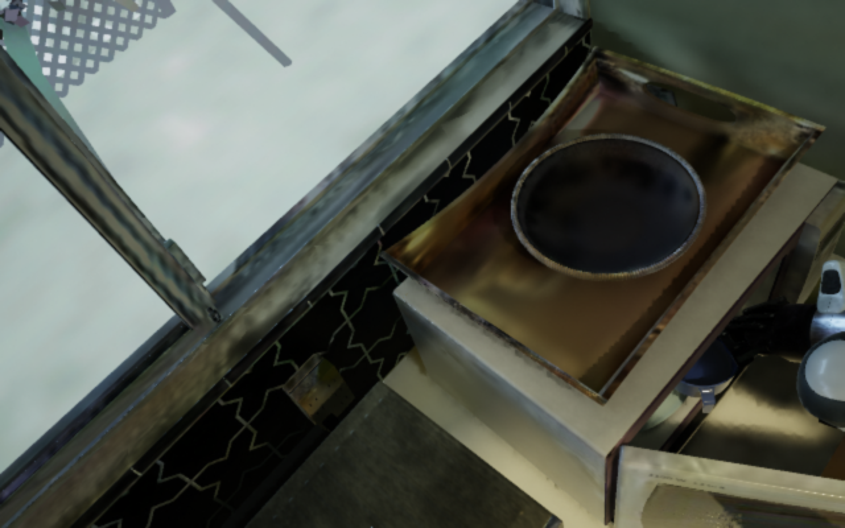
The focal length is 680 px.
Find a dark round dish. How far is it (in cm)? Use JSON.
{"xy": [589, 182], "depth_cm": 97.7}
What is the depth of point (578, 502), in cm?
101.2
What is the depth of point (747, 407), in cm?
107.3
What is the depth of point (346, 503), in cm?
85.8
